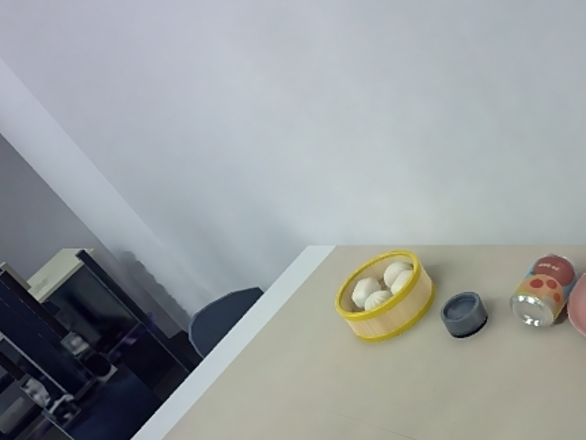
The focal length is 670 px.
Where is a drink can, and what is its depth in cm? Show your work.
Location: (528, 299)
Opposite edges: (523, 322), (566, 257)
Apparent size = √((566 - 523)² + (322 - 257)²) = 78 px
Real size ≈ 10.6 cm
Distance = focal length · real size / apparent size = 670 · 10.6 / 78 = 91.1 cm
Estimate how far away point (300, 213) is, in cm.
152.8
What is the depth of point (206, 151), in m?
1.595
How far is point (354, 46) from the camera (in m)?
1.017
